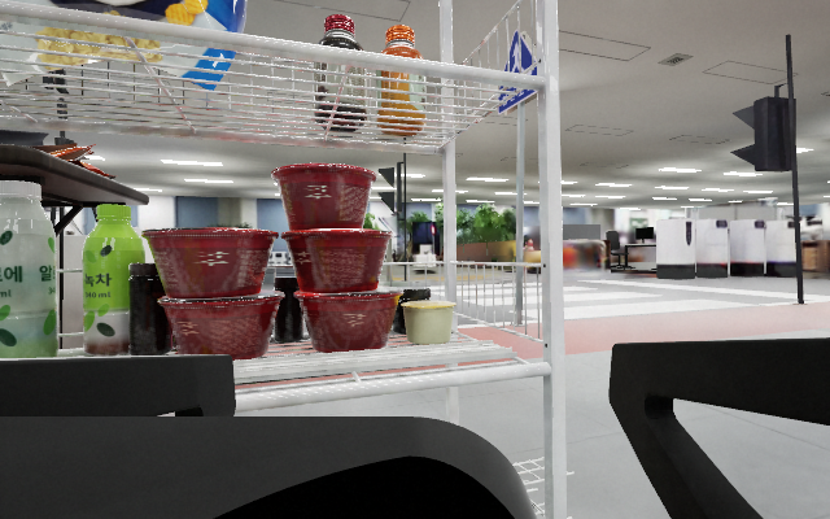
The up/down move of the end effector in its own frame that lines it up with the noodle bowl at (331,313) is 80 mm down.
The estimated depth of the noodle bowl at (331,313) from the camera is 427 mm.
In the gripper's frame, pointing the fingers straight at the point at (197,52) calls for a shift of 215 mm left and 179 mm up.
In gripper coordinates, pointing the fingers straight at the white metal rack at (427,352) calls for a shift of 11 mm right and 115 mm down.
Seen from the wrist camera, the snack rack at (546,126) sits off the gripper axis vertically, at 104 mm up.
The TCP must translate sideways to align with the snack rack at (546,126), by 120 mm right.
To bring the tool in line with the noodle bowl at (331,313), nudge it left.
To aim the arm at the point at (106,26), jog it 208 mm left and 153 mm up.
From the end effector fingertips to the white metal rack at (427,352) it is 325 mm.
